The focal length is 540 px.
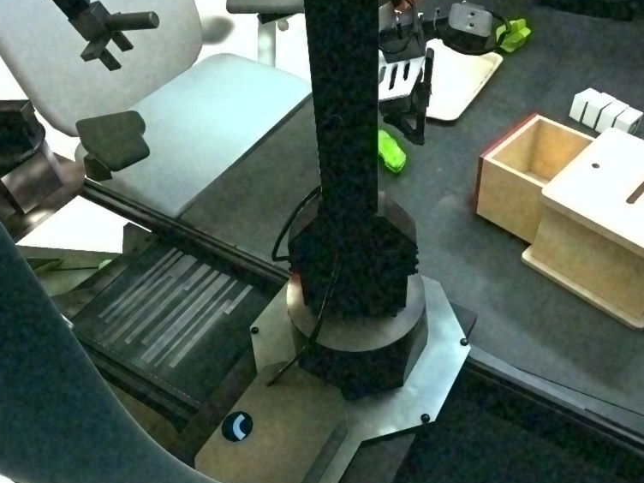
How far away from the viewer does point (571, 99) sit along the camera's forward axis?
0.83 metres

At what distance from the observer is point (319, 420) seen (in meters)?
0.43

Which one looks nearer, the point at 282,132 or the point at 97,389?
the point at 97,389

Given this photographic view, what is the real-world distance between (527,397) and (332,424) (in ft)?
0.65

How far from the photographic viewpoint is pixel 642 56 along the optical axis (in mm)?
899

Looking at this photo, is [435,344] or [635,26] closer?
[435,344]

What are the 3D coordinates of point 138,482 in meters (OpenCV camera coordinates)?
(-0.075, 0.099, 0.226)

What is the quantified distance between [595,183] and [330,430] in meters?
0.37

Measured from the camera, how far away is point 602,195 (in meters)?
0.54

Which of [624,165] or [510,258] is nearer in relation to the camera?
[624,165]

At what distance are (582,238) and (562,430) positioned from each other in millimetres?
195

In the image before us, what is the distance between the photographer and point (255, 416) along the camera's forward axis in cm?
43.8

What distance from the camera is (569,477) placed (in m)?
0.46

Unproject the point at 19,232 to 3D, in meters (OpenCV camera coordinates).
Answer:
(-0.373, -0.011, 0.693)

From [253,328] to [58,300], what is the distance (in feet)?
0.85

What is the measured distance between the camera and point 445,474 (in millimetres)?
477

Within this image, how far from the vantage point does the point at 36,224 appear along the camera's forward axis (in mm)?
707
